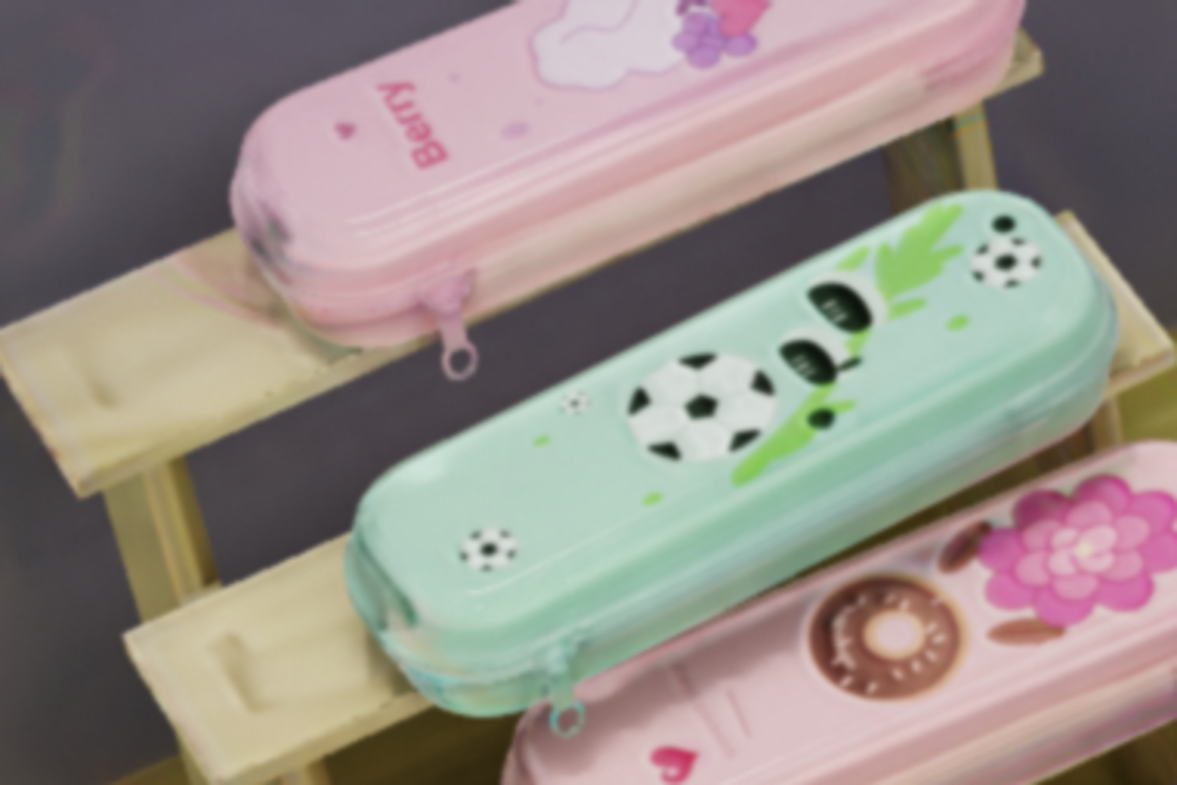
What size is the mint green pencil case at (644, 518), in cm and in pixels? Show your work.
Actual size: about 21.8 cm
Edges: (386, 648), (1108, 287)
Size in the image = sqrt((1108 - 386)^2 + (648 - 287)^2) = 807 px
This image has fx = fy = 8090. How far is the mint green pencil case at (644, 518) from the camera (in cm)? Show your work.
Depth = focal length * actual size / size in the image = 8090 * 21.8 / 807 = 218.5 cm
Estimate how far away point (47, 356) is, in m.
2.17
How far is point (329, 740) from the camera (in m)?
2.15
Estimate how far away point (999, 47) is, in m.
2.18
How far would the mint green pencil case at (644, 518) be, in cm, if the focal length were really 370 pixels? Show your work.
Depth = focal length * actual size / size in the image = 370 * 21.8 / 807 = 10.0 cm
